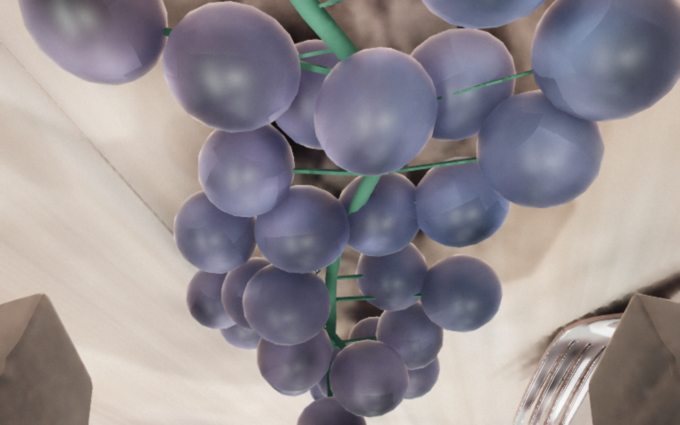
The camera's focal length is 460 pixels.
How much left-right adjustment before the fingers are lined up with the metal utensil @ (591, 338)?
82 millimetres to the right
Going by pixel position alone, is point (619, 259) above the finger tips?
yes
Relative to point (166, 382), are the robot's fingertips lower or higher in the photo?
higher
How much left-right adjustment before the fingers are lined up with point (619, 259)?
74 millimetres to the right
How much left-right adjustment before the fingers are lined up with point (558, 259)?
58 millimetres to the right
